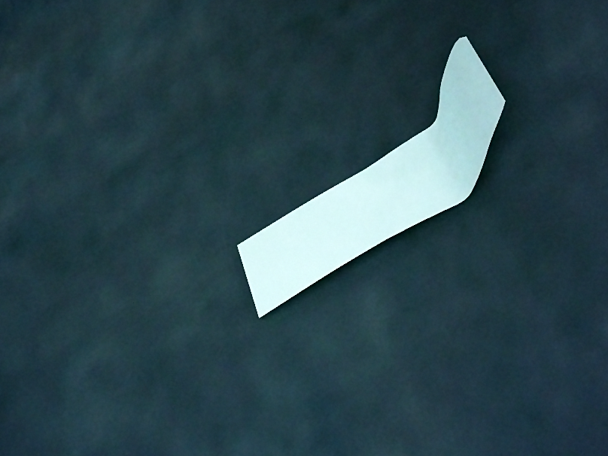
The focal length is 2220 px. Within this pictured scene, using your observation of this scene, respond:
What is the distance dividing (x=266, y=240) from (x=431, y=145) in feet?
0.13

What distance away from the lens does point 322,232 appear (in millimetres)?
434

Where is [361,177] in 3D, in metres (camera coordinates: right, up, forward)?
(0.011, 0.010, 0.436)

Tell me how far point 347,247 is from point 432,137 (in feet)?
0.09

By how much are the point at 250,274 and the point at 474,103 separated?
0.06m

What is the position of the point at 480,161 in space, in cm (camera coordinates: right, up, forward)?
(3.3, 1.2, 41.3)

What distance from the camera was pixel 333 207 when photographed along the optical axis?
43.6 centimetres

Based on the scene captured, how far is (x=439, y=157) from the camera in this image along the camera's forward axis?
16.83 inches

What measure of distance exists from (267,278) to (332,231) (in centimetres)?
1.6

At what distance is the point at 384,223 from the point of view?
42.7 cm

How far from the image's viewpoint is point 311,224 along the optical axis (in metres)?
0.44

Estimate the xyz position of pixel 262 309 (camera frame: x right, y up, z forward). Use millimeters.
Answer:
(-8, -16, 435)

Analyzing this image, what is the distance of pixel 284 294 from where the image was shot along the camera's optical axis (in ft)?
1.42

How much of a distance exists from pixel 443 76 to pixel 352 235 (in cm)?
3.7

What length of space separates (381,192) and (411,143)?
0.037 ft

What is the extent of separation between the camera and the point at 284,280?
1.426 feet

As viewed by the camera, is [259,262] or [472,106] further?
[259,262]

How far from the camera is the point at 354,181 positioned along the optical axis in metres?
0.44

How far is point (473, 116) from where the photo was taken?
0.41 m

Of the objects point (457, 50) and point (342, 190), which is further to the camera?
point (342, 190)
